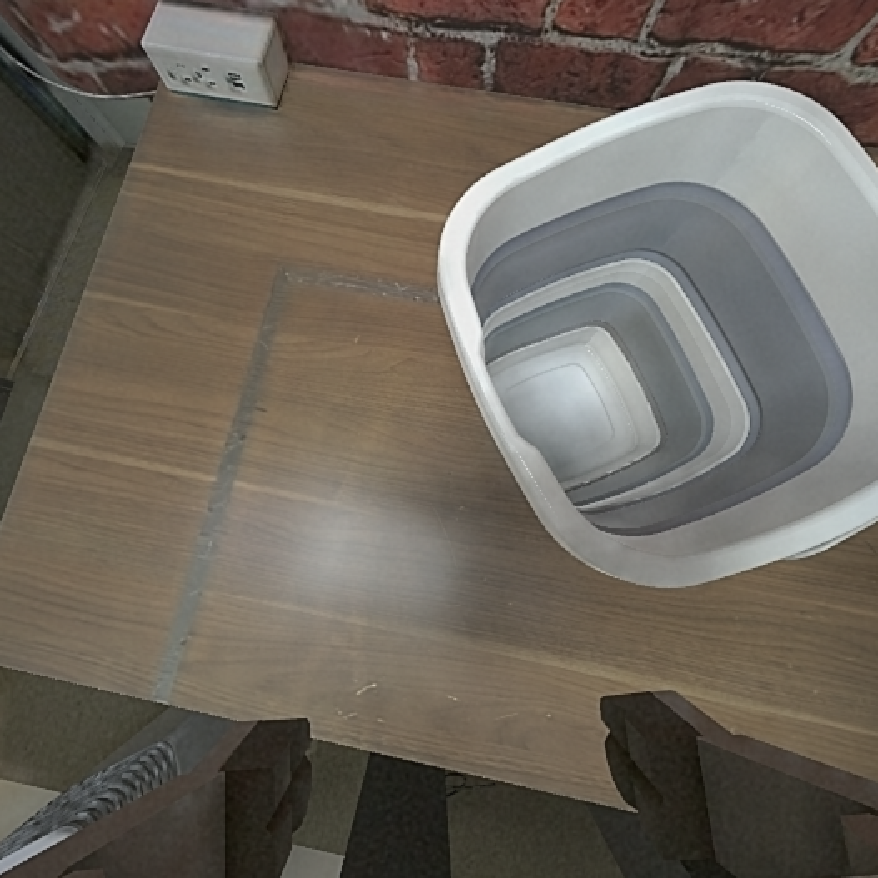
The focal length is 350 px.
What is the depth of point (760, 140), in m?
0.20
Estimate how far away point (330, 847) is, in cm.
108.2
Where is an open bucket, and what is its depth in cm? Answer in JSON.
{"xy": [705, 289], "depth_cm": 26.2}
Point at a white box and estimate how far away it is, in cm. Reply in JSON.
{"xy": [259, 50], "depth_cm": 38.5}
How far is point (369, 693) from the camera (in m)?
0.34
